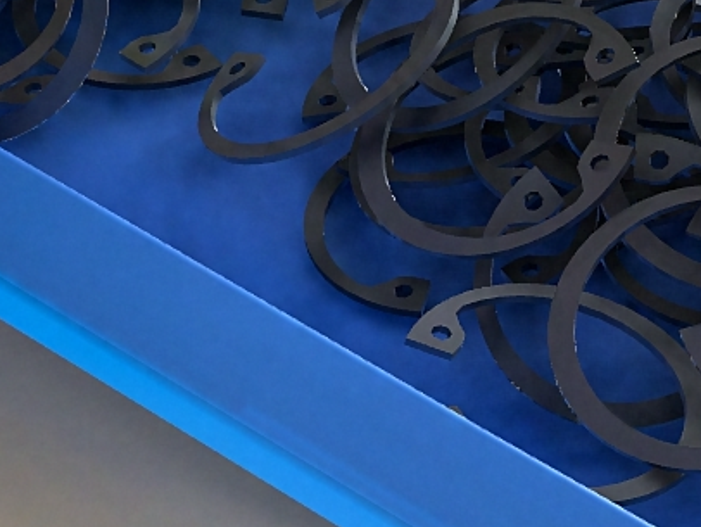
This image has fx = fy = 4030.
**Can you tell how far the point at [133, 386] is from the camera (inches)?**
16.7 inches

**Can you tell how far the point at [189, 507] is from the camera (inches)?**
17.8 inches

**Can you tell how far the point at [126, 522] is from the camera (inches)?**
17.7 inches

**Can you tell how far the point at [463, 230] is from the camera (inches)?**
18.4 inches

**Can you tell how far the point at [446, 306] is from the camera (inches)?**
17.6 inches

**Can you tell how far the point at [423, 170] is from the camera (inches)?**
19.2 inches

